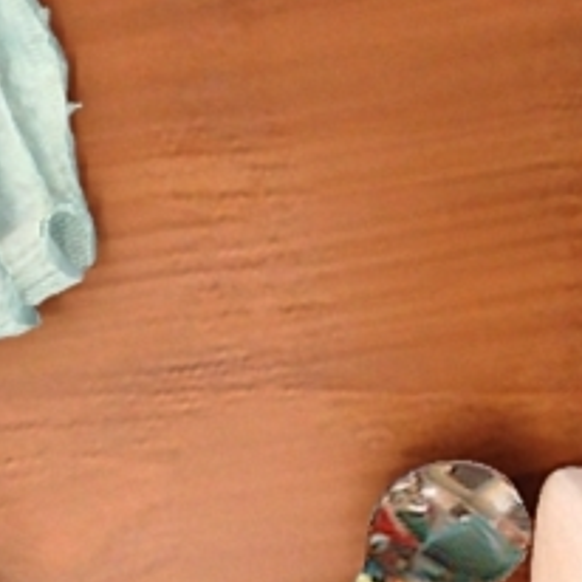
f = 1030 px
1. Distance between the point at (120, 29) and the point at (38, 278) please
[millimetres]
Estimated: 55 millimetres.
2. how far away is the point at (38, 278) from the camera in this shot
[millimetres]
The point at (38, 278) sits about 228 millimetres away.
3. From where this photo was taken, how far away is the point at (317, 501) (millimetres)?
The depth is 240 millimetres.
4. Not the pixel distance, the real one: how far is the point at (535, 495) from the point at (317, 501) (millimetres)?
approx 48 millimetres
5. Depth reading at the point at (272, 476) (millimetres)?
The camera is 241 millimetres from the point at (272, 476).
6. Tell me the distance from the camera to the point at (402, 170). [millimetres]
Roughly 219 millimetres from the viewpoint.
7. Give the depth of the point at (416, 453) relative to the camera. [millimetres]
234 millimetres.
